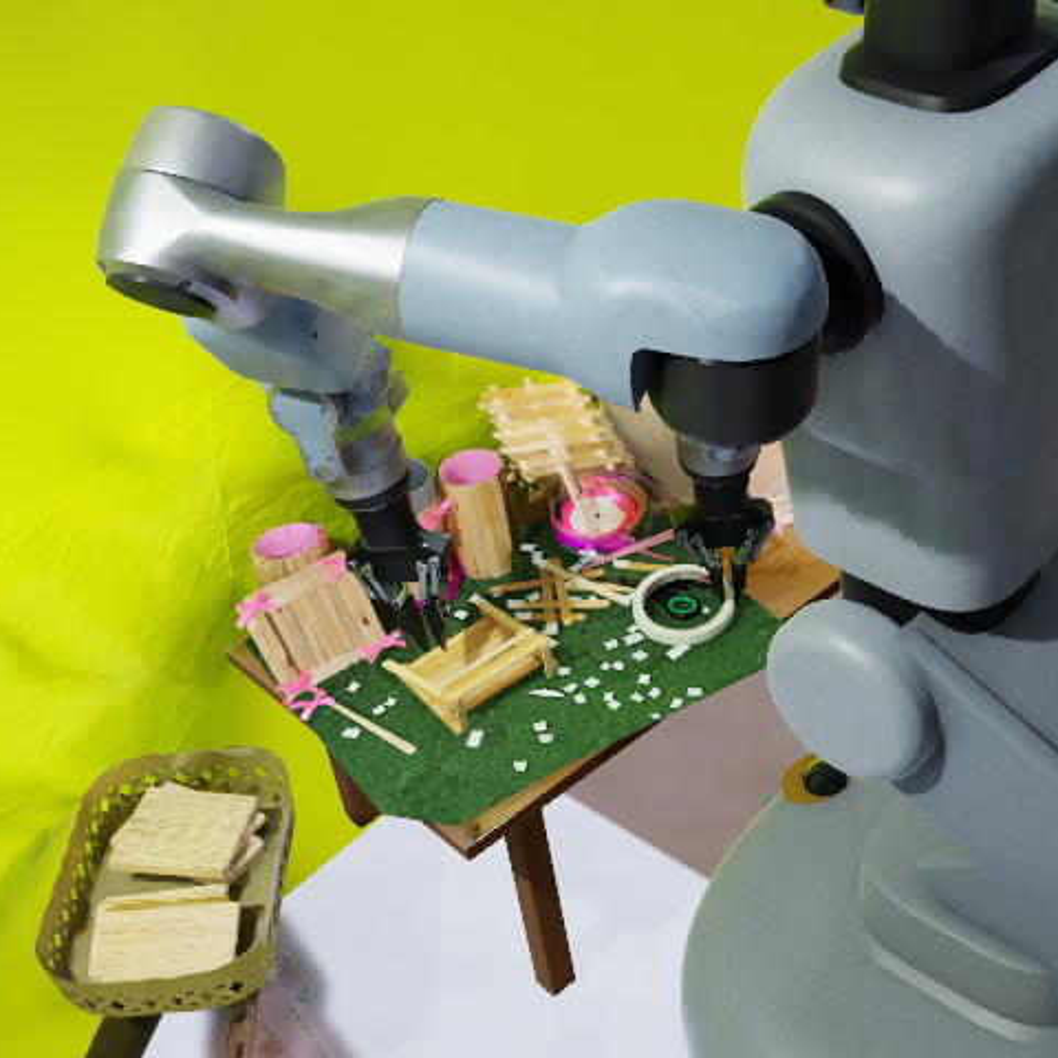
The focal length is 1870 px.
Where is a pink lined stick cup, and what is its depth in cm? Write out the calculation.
Location: (486, 558)
Edges: (466, 449), (491, 577)
Apparent span = sqrt((491 - 466)^2 + (577 - 449)^2) = 130 px
Real span: about 12.8 cm
Depth = focal length * real span / apparent span = 1870 * 12.8 / 130 = 184.1 cm
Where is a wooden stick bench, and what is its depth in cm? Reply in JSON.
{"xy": [516, 660], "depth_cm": 169.0}
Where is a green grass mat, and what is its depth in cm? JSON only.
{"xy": [391, 783], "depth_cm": 164.3}
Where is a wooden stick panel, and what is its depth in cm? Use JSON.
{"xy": [563, 446], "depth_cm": 190.2}
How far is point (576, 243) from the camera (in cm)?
105.7
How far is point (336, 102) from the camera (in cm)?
155.7
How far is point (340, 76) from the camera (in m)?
1.552
